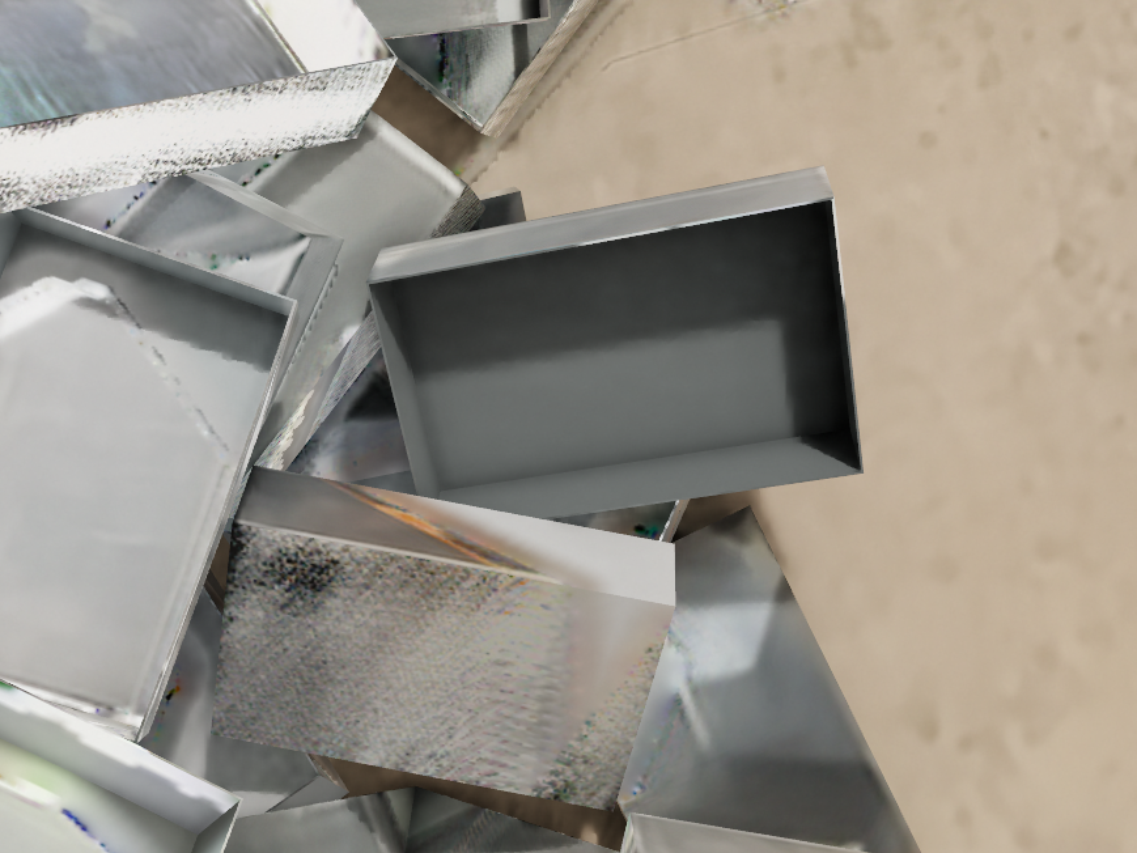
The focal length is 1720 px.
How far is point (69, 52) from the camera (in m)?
0.767
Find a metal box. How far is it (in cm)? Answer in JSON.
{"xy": [529, 632], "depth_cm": 78.6}
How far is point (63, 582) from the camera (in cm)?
76.7
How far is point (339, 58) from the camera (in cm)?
79.9
